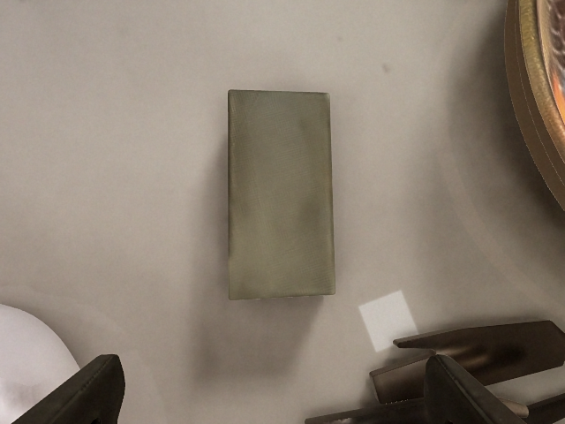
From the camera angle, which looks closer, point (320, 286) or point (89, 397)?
point (89, 397)

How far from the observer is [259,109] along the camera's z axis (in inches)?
7.15

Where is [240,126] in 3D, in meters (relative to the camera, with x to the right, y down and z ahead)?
(-0.021, -0.044, 0.180)

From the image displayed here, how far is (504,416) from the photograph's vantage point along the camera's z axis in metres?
0.07

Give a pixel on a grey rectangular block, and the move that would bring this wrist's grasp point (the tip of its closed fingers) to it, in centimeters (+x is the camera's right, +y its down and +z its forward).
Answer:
[272, 173], offset (-0.3, -6.3, 7.9)

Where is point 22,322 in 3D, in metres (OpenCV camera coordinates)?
(-0.133, 0.057, 0.180)

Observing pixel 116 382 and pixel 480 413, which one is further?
pixel 116 382

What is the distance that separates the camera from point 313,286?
0.549 ft

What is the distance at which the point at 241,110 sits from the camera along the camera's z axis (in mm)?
181

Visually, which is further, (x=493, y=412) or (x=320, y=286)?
(x=320, y=286)

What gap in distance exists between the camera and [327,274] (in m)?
0.17

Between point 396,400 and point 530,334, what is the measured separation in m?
0.08

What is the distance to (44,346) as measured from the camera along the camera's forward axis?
17.5cm

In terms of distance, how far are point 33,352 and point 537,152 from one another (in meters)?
0.27

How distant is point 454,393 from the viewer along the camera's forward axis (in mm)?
82

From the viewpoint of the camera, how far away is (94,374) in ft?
0.27

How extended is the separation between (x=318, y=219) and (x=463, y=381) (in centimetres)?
10.0
